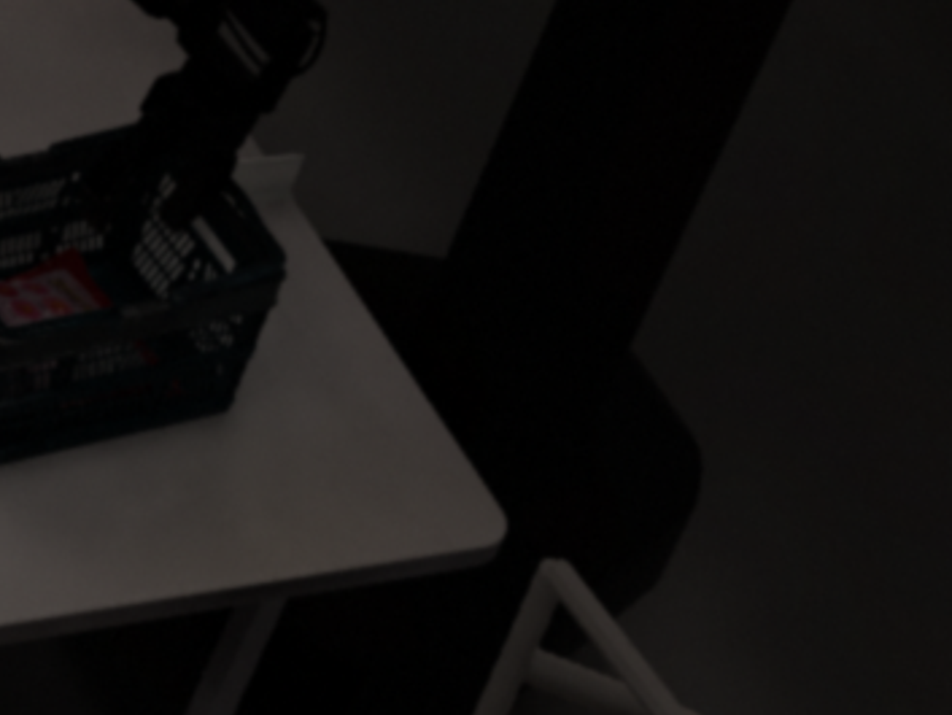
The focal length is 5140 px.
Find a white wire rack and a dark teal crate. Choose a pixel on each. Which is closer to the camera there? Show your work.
White wire rack: pixel (532, 665), depth ~ 357.5 cm
Dark teal crate: pixel (260, 260), depth ~ 435.5 cm
Comparison: 357.5 < 435.5
Closer: white wire rack
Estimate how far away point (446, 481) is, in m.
4.45
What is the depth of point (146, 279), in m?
4.53
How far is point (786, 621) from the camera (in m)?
5.63
